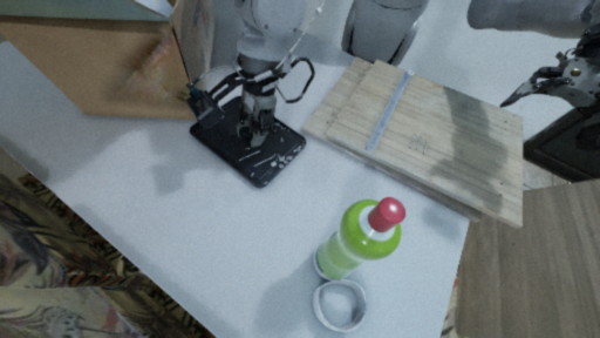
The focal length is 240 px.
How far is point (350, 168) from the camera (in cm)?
54.5
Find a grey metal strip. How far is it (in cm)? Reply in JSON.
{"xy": [400, 86], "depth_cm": 67.3}
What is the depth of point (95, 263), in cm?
57.3
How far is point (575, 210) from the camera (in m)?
0.606
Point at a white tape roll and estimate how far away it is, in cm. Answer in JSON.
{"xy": [358, 291], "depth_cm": 39.9}
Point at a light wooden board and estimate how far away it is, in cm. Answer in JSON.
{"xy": [465, 136], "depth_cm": 59.1}
